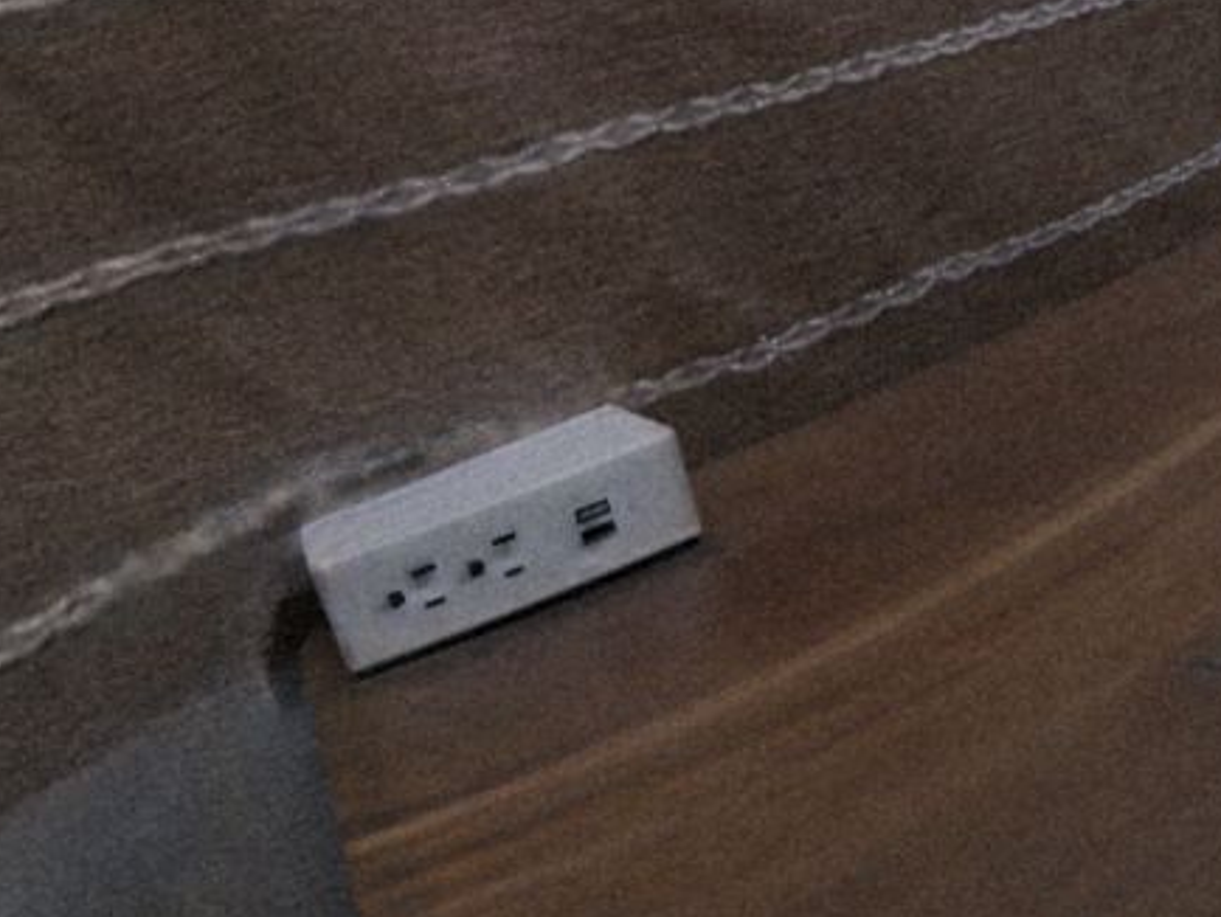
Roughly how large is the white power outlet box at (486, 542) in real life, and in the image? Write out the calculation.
Real size: about 13.8 cm
Edges: (324, 607), (683, 464)
Apparent size = sqrt((683 - 324)^2 + (607 - 464)^2) = 386 px
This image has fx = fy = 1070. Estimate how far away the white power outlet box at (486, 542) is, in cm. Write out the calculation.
Depth = focal length * real size / apparent size = 1070 * 13.8 / 386 = 38.3 cm
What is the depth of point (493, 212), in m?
0.406
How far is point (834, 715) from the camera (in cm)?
26.0
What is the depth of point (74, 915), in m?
0.346
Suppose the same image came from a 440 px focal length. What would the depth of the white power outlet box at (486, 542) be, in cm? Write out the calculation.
Depth = focal length * real size / apparent size = 440 * 13.8 / 386 = 15.7 cm
